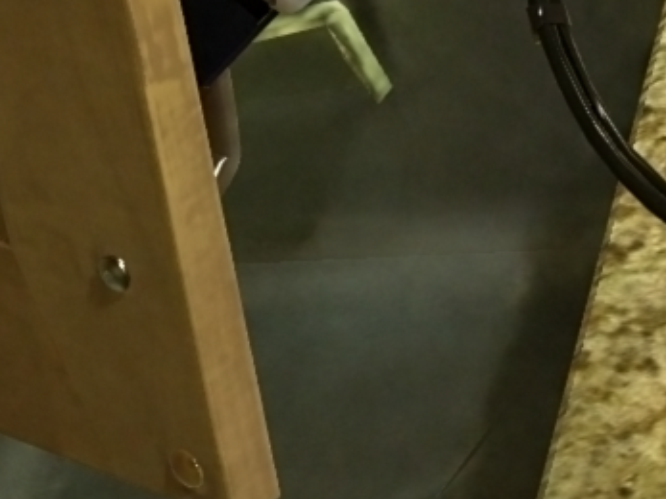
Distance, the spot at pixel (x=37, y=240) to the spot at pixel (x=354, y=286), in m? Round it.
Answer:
Estimated: 1.5 meters.
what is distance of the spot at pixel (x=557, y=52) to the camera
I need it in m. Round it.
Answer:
The depth is 1.1 meters.
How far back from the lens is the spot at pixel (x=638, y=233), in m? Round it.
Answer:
It's roughly 2.1 meters from the lens.
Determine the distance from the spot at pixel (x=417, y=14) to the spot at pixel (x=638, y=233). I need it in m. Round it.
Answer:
About 0.4 meters apart.
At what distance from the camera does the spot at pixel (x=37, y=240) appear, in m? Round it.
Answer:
The camera is 1.0 meters from the spot at pixel (x=37, y=240).
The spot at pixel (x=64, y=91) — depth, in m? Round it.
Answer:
I'd estimate 1.0 meters.
